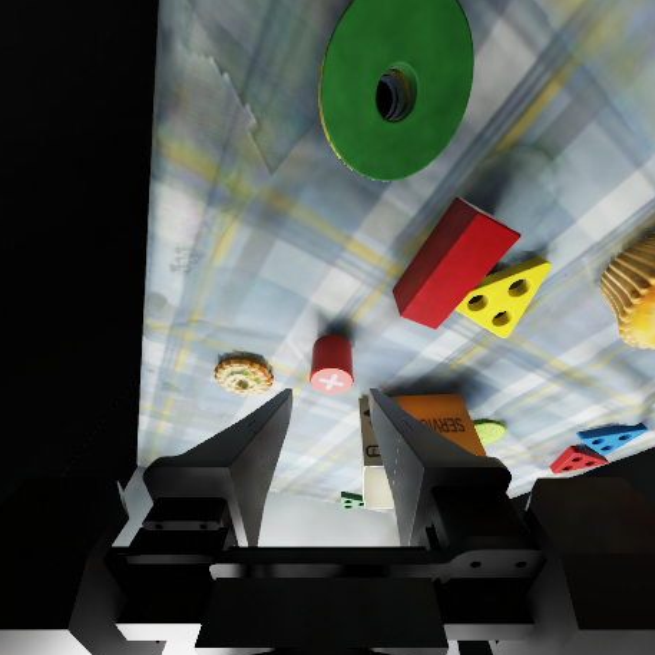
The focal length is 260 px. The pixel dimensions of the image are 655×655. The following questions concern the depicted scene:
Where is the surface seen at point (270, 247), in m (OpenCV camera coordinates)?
(-0.030, -0.044, 0.138)

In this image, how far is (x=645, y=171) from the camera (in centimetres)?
10.8

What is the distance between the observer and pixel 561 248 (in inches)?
5.24

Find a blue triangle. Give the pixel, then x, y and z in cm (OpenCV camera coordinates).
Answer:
(599, 440), at (27.2, 11.1, 25.4)

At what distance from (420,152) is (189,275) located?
0.439 ft

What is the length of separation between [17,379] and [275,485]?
45.0 centimetres

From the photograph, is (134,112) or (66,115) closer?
(66,115)

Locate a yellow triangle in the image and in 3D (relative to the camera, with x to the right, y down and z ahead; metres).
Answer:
[535, 268], at (0.110, -0.032, 0.132)

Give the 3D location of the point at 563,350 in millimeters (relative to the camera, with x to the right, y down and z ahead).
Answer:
(171, 15, 182)

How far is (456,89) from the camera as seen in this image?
7.1 cm

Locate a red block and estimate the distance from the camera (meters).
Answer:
(456, 234), 0.108 meters

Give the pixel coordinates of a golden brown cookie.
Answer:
(255, 376)

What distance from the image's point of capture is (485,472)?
0.269ft

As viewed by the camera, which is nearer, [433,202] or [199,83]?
[199,83]

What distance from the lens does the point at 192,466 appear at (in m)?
0.084

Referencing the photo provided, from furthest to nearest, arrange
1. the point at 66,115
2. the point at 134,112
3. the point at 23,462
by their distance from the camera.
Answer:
the point at 134,112 > the point at 66,115 > the point at 23,462

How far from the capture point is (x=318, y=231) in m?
0.132

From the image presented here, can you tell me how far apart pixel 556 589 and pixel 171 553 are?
10.2 cm

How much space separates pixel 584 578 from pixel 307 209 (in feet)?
0.488

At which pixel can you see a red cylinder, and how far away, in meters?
[326,359], 0.161 meters

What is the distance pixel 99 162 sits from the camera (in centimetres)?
59.8

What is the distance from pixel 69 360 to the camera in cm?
49.2
